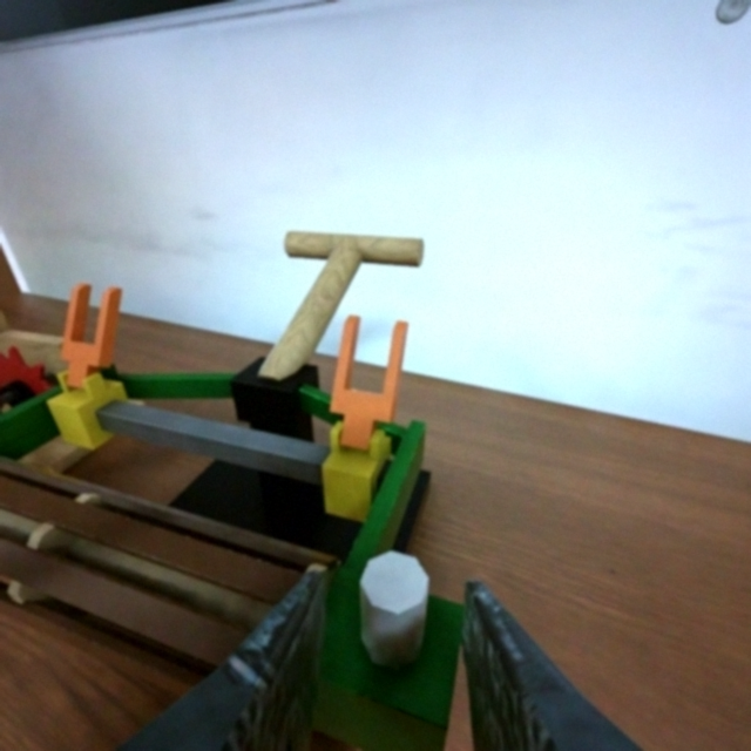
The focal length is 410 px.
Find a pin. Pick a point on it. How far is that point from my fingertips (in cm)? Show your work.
Where the fingertips would meet: pixel (393, 598), depth ≈ 8.8 cm
Pin: pixel (399, 595), depth ≈ 8.7 cm
Ahead = object depth − fingertip depth = 8.7 − 8.8 = -0.1 cm
Right of the fingertips ≈ 0.1 cm
Down from the fingertips ≈ -0.1 cm
Straight-line distance = √(ahead² + right² + down²) = √((-0.1)² + 0.1² + (-0.1)²) = 0.2 cm
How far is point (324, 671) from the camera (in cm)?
9.4
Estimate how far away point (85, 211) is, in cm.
64.1
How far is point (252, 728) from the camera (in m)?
0.046
